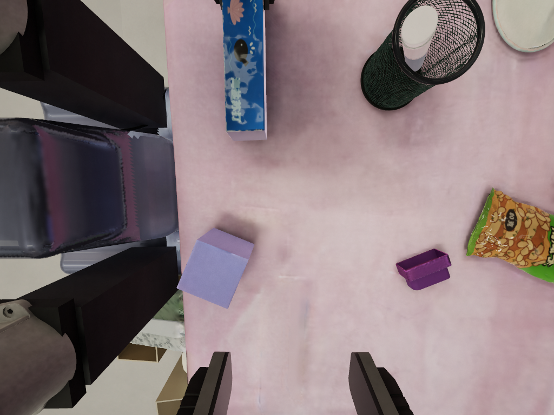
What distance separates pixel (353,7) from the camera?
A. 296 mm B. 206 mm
A
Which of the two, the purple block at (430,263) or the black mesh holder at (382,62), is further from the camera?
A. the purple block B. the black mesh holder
A
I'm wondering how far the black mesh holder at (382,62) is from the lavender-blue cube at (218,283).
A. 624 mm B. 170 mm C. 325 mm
C
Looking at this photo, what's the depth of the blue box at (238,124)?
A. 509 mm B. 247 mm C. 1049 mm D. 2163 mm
B
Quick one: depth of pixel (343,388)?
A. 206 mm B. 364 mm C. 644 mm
B
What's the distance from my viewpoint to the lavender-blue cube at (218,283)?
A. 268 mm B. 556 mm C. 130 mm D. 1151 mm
A
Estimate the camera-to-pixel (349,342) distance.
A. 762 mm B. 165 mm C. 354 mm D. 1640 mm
C
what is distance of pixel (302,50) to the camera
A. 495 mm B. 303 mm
B
